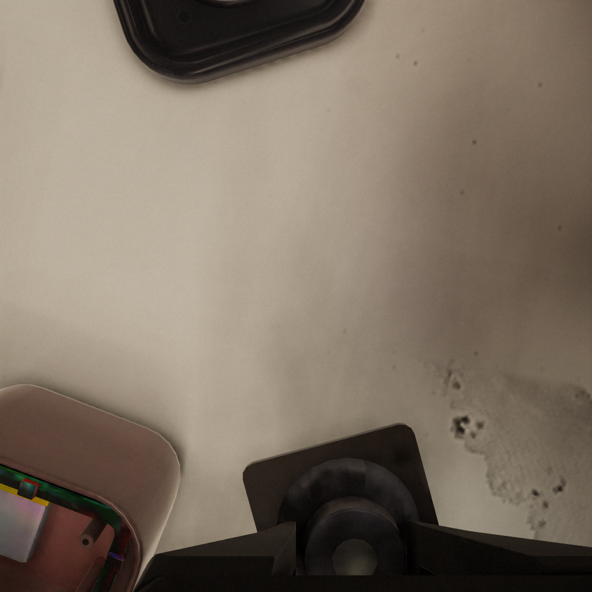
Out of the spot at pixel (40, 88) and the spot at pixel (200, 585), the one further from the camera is the spot at pixel (40, 88).
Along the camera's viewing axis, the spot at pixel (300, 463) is 0.16 meters out.
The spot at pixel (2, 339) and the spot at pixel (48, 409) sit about 0.04 meters from each other.
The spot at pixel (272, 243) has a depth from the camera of 0.20 meters.
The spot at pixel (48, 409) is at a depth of 0.19 meters.
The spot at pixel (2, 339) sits 0.20 meters from the camera.
